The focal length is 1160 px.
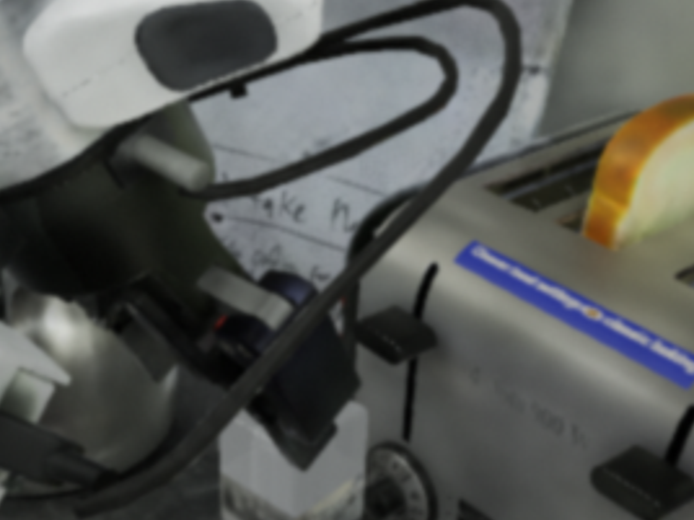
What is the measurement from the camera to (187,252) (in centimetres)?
34.0

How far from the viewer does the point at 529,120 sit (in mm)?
712

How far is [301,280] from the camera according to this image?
33.9 centimetres

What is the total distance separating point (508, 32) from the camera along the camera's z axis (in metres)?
0.293

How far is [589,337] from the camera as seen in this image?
48.1cm

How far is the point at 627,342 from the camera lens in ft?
1.549

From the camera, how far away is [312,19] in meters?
0.280

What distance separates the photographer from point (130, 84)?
0.281 m
